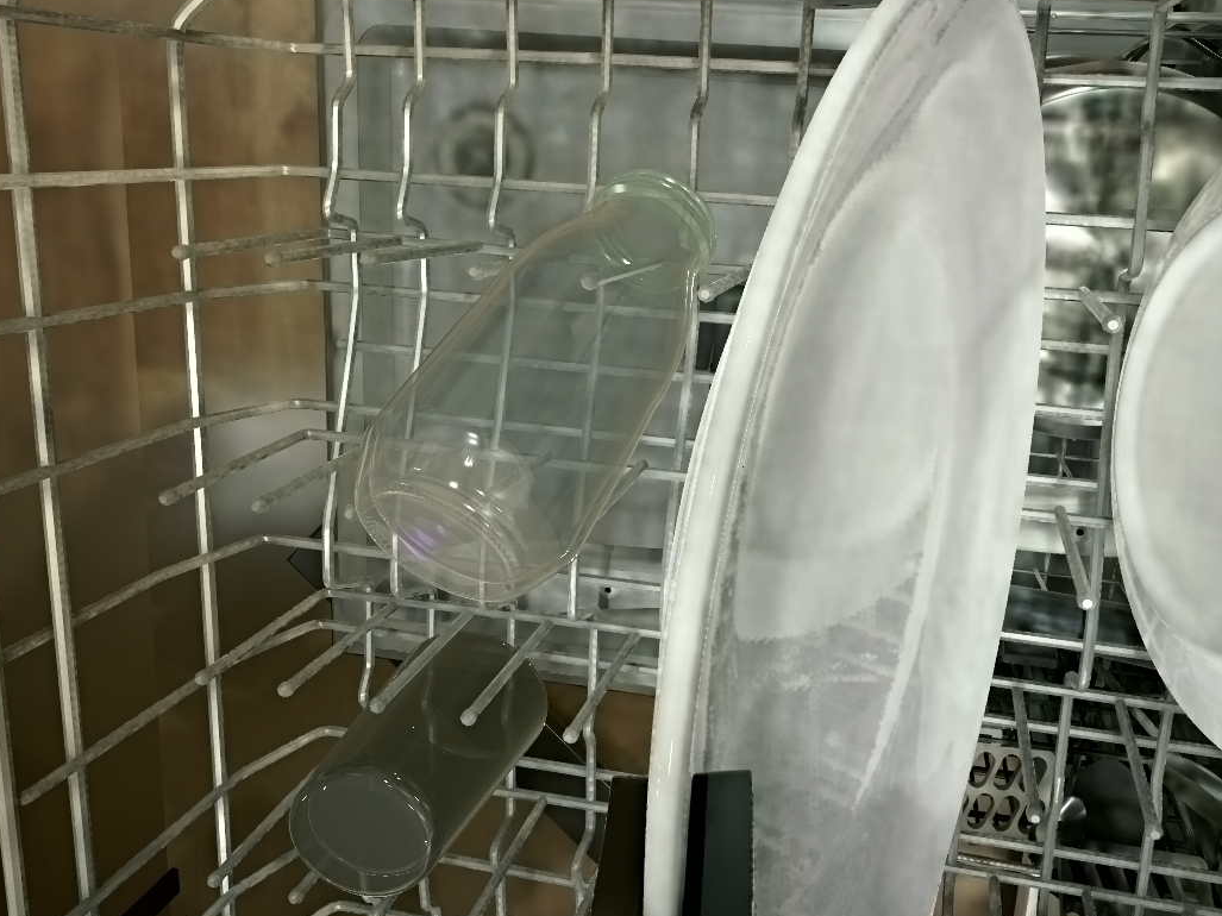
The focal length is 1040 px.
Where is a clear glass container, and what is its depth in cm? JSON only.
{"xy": [450, 491], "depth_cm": 28.8}
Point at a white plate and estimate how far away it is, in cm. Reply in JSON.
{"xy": [821, 401], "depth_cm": 15.8}
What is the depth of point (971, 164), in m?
0.21
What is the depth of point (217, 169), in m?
0.42
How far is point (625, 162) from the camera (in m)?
0.83
